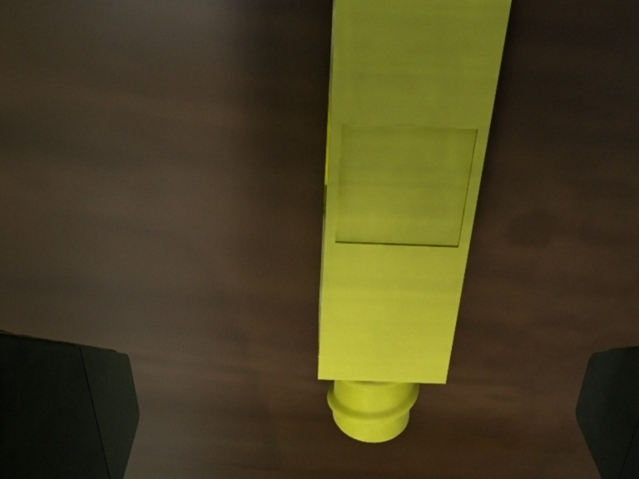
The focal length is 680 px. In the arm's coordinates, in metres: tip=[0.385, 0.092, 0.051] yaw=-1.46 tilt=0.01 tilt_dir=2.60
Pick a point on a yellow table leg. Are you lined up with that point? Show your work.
Yellow table leg: pixel (382, 71)
Going straight down, the gripper lands at: (347, 180)
Gap right in the image ≈ 0.005 m
Gap up in the image ≈ 0.022 m
Image right, in the arm's axes = (cos(yaw), sin(yaw)) = (cos(-1.46), sin(-1.46)) = (0.111, -0.994)
Image up, in the arm's axes = (-sin(yaw), cos(yaw)) = (0.994, 0.111)
Move = gap right · image right + gap up · image up = 0.005 · (0.111, -0.994) + 0.022 · (0.994, 0.111) = (0.022, -0.003) m
New position = tip + move = (0.385, 0.092) + (0.022, -0.003) = (0.407, 0.089) m
Length of the move = √(0.022² + (-0.003)²) = 0.022 m
Lined up (within 0.02 m)? 0.022 ≥ 0.02, so no
